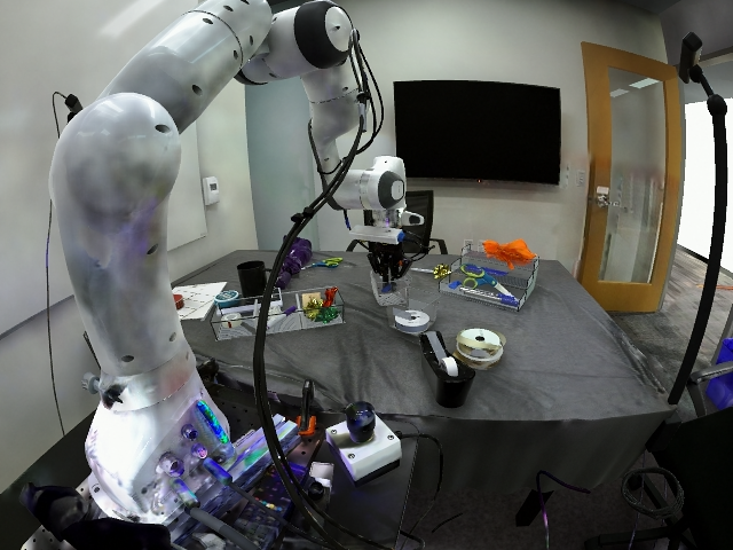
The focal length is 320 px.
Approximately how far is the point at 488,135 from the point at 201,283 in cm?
201.2

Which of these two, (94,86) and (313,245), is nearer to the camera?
(94,86)

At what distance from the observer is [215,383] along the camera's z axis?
0.550 m

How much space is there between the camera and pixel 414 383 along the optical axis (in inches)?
21.79

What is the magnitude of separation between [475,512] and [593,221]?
210.8cm

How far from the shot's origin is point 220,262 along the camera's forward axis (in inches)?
52.43

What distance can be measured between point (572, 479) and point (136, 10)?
6.334 ft

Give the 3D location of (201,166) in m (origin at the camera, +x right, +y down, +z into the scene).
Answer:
(-0.736, -0.481, 1.221)

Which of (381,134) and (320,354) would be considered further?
(381,134)

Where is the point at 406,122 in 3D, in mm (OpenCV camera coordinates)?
(284, -1101, 2089)

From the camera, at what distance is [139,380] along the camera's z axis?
24.1 cm

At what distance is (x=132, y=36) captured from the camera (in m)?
0.691

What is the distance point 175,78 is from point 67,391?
1.012 metres

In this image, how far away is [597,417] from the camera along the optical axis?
0.397 m

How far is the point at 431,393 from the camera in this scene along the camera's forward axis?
1.706ft

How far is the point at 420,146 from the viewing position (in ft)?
6.998
